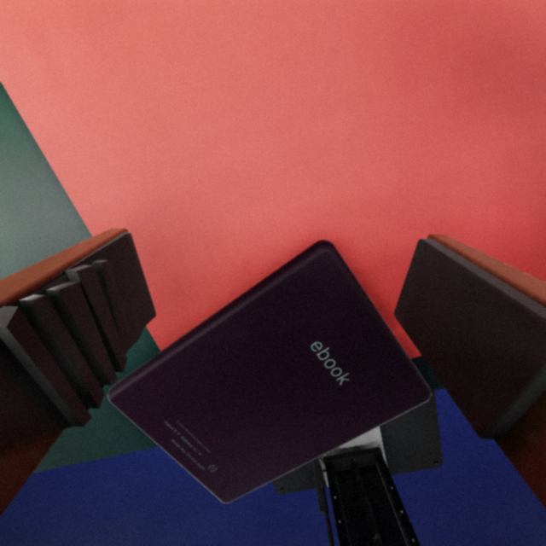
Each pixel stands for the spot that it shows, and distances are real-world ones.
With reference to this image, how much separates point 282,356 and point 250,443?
0.065 metres

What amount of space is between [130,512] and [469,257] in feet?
6.486

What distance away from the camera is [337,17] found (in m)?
0.094

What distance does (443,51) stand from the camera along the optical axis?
0.097 m

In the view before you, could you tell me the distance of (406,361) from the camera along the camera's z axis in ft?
0.417

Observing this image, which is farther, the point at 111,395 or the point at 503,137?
the point at 111,395

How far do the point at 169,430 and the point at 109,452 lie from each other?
6.2 centimetres

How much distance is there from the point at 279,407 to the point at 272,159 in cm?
13.3

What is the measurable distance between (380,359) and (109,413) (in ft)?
0.566

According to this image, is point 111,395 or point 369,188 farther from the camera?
point 111,395

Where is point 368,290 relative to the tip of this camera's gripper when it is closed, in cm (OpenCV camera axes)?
(4.9, 0.8, 5.8)

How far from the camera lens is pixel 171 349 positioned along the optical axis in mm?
129

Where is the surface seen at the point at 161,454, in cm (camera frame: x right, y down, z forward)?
(-55.2, 89.9, 116.6)

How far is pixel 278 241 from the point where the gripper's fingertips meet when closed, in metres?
0.055

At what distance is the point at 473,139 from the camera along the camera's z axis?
0.105 m

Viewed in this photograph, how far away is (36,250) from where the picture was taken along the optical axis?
0.125 meters

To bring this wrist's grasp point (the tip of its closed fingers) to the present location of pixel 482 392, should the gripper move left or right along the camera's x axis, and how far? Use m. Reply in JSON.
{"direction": "right", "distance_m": 0.036}

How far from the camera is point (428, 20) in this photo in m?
0.094

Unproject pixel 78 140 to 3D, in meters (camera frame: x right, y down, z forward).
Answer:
(-0.089, -0.061, 0.108)

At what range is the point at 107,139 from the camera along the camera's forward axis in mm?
108

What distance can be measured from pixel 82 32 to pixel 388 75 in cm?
12.8

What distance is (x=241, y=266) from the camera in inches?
4.83

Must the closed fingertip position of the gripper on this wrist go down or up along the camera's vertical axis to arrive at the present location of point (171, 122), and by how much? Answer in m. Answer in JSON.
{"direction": "up", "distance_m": 0.069}

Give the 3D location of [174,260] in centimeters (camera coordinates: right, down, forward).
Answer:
(-5.1, -0.6, 12.2)

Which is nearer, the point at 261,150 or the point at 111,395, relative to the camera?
the point at 261,150
